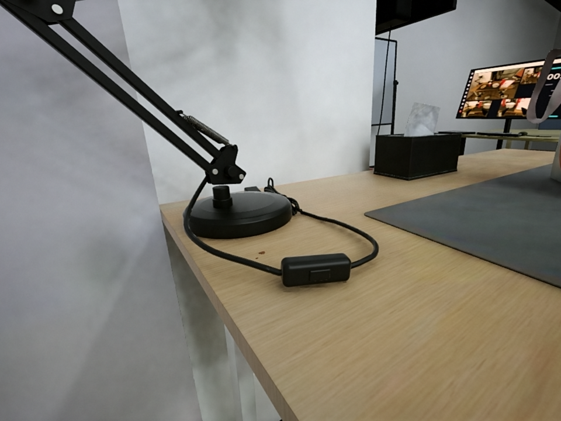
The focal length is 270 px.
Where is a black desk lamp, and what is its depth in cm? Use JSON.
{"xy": [38, 19], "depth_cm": 21.0}
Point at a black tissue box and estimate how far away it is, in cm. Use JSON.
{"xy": [402, 149], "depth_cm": 61.1}
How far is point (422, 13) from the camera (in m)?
0.769
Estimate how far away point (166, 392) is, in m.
0.506
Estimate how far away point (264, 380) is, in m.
0.157
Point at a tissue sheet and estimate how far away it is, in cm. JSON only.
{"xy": [421, 119], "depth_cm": 69.3}
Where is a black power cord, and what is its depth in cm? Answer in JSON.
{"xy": [295, 268], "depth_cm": 21.1}
